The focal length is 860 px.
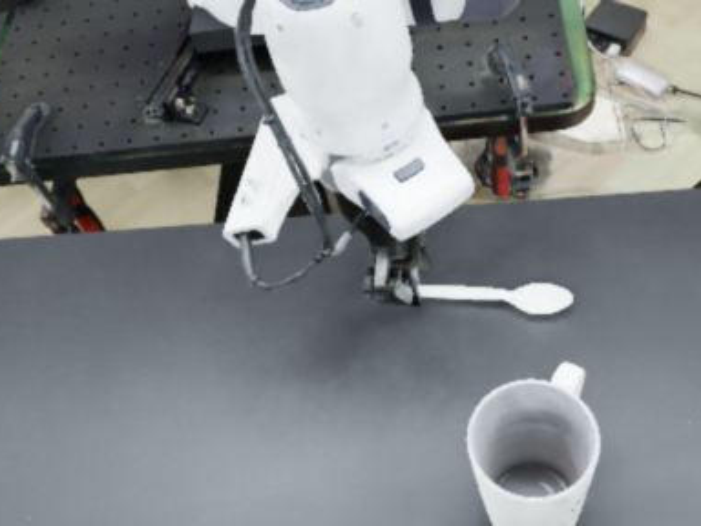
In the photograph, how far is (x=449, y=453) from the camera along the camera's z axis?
68.8cm

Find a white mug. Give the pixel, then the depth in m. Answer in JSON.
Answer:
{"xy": [544, 462], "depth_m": 0.659}

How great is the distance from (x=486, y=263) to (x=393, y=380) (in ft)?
0.47

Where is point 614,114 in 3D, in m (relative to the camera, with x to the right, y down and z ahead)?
(0.556, -0.314, 1.788)

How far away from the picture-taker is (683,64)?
6.193 ft

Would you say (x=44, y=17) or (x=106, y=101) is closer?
(x=106, y=101)

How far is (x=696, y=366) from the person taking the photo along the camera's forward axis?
0.69 metres

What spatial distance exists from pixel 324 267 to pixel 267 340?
9.0 cm

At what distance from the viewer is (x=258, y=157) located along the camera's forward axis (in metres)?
0.65

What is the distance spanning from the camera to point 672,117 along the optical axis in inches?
71.16

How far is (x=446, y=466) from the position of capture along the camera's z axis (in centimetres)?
68.2

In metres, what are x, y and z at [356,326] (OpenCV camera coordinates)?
(0.006, 0.057, 0.771)

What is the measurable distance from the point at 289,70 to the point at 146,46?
53.4 cm

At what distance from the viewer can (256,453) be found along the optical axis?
718 millimetres

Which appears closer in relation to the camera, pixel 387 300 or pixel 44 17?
pixel 387 300

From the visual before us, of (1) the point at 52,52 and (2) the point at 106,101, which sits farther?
(1) the point at 52,52

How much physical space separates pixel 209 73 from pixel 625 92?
1.21 meters

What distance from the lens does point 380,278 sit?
660 mm
